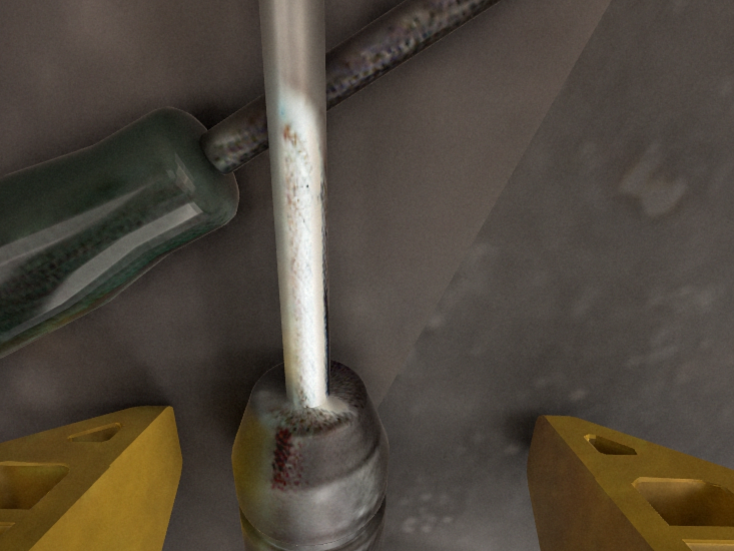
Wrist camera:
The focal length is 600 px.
Query: Estimate how far from the lens the green handled screwdriver near (38, 219) is.
Result: around 6.1cm
Query: Assess if the surface at (50, 153) is at a larger distance from the camera than the surface at (17, 406). Reply YES or NO.
Result: NO
Query: Check whether the surface at (208, 292) lies at a greater depth than the surface at (342, 78). Reply YES or NO.
Result: YES
Query: the depth at the surface at (22, 387)?
Result: around 9.2cm
Query: the camera and the surface at (247, 119) less than 2.8cm apart? Reply YES or NO.
Result: NO
Query: How far from the camera would you say the surface at (233, 240) is?
Result: around 8.0cm
Query: Based on this photo, what's the distance between the green handled screwdriver near (38, 219) and the surface at (247, 119)?
Result: around 2.3cm
